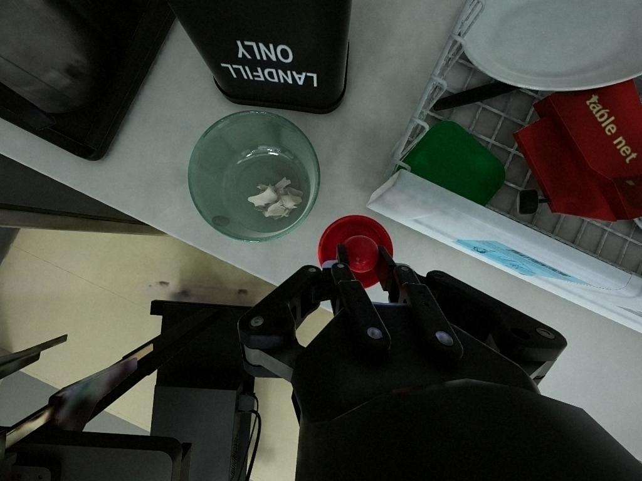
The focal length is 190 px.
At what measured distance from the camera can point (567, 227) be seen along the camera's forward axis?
11.37 inches

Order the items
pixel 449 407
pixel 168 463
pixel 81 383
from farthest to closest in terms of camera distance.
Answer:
1. pixel 81 383
2. pixel 168 463
3. pixel 449 407

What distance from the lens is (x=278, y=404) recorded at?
1.124m

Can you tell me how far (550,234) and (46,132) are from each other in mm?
713

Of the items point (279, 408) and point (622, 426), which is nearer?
point (622, 426)

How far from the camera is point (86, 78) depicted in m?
0.245

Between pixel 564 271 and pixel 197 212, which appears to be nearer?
pixel 564 271

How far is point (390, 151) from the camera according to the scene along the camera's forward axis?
11.28 inches

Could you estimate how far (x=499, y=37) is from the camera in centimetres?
26.9

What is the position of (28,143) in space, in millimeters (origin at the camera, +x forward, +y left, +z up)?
(281, 425, 142)

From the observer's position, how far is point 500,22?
0.899 ft

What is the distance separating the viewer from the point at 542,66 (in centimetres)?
24.5

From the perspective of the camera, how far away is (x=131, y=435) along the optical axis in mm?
274

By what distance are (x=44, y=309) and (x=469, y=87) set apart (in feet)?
6.848

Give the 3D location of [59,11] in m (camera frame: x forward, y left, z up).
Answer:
(0.206, 0.279, 0.245)

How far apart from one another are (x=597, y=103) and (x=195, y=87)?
19.81 inches
